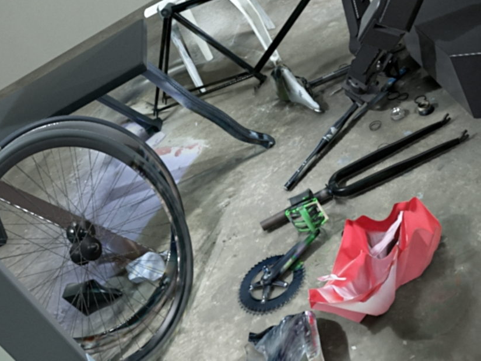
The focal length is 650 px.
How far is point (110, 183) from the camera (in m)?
2.657
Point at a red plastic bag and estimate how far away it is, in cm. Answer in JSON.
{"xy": [362, 273], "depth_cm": 137.2}
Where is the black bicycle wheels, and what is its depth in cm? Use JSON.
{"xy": [121, 153], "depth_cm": 183.6}
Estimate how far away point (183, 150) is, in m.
2.553
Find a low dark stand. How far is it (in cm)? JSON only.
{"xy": [124, 51], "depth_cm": 222.2}
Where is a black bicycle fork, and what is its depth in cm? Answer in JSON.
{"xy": [335, 178], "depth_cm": 185.3}
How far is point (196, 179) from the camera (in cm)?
232.2
